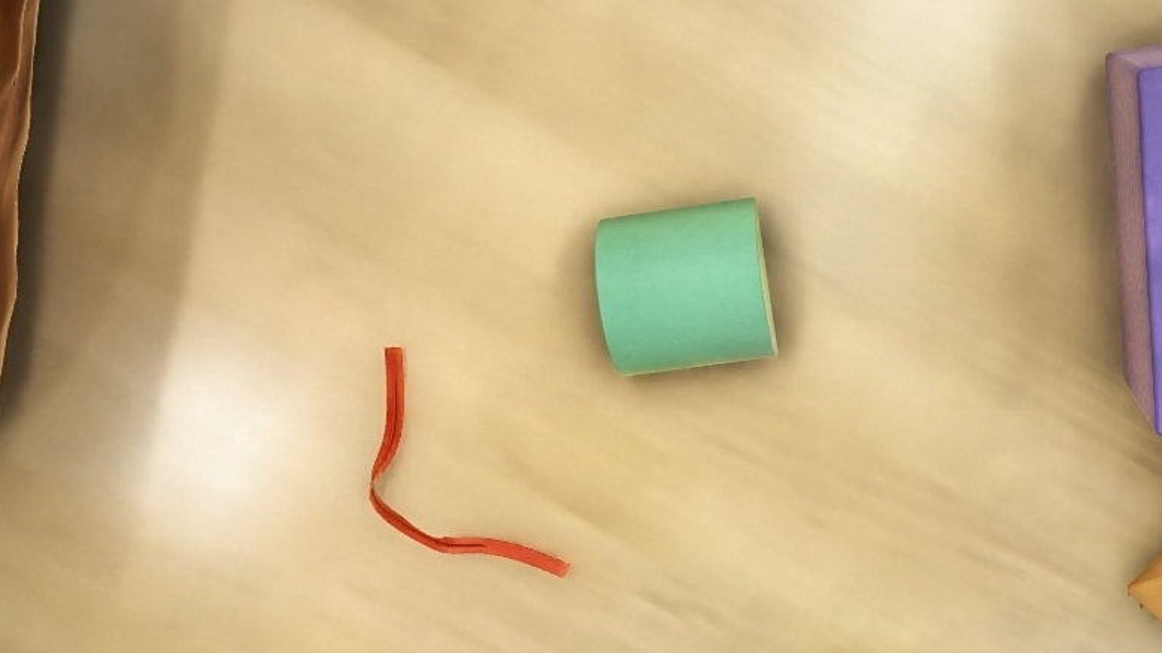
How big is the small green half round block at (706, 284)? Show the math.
True size: about 3.7 cm
Endpoints: (598, 300), (766, 276)
Apparent size = sqrt((766 - 598)^2 + (300 - 276)^2) = 170 px
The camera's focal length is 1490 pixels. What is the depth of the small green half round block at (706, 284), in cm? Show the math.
Distance from the camera = focal length * true size / apparent size = 1490 * 3.7 / 170 = 32.4 cm
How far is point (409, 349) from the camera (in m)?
0.352
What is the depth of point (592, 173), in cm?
33.7
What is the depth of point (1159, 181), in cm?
29.3
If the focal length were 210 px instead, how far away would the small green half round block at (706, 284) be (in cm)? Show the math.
Distance from the camera = focal length * true size / apparent size = 210 * 3.7 / 170 = 4.6 cm
